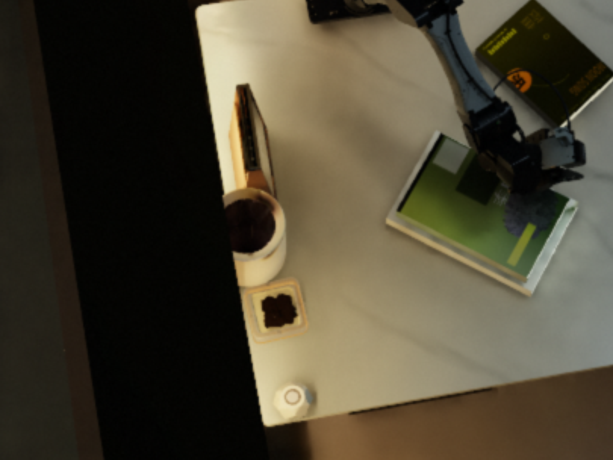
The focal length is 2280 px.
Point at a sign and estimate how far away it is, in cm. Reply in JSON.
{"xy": [242, 118], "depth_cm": 387.8}
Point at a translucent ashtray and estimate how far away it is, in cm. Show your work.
Pixel: (267, 312)
Edges: (248, 317), (304, 303)
Size in pixels = sqrt((304 - 248)**2 + (317 - 303)**2) = 58 px
Actual size ~ 9.9 cm
Depth = focal length * actual size / size in pixels = 2280 * 9.9 / 58 = 389.2 cm
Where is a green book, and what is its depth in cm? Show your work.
Pixel: (445, 203)
Edges: (417, 174), (547, 241)
Size in pixels = sqrt((547 - 417)**2 + (241 - 174)**2) = 146 px
Actual size ~ 26.1 cm
Depth = focal length * actual size / size in pixels = 2280 * 26.1 / 146 = 407.6 cm
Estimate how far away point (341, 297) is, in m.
4.02
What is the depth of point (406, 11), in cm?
379.5
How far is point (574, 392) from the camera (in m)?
4.77
